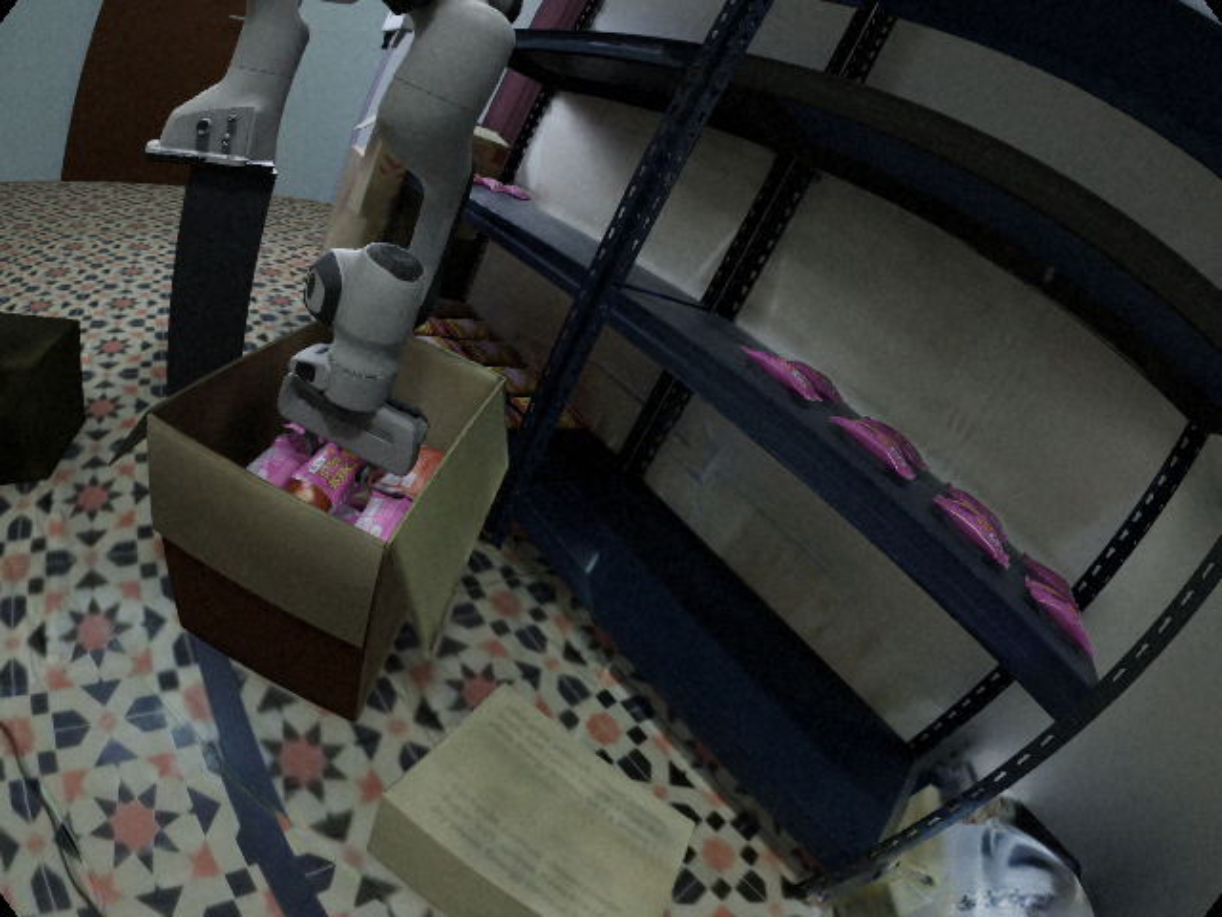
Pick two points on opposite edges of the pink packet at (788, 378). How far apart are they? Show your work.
Real span ≈ 14.1 cm
Edges: (739, 345), (821, 401)
Span in the image = sqrt((821 - 739)^2 + (401 - 345)^2) = 99 px
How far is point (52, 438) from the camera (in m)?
0.530
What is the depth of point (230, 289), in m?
0.631
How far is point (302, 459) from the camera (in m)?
0.652
